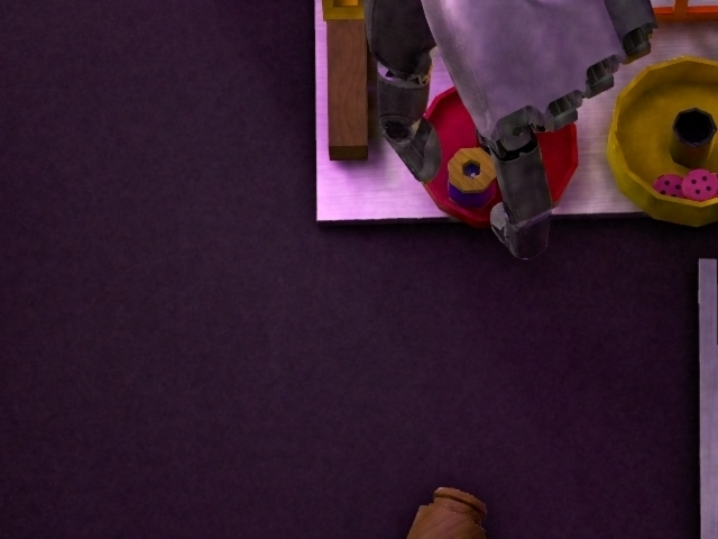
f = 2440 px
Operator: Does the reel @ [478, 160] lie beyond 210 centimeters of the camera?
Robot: no
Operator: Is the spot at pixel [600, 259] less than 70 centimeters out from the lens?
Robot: no
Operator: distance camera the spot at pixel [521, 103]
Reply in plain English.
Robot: Maybe 96.1 centimeters.
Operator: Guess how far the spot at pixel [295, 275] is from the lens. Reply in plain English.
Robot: 111.1 centimeters or so.
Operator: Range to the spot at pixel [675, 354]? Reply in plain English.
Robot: Looks like 109.0 centimeters.
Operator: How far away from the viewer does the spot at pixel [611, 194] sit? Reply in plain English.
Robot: It's roughly 111.5 centimeters from the lens.
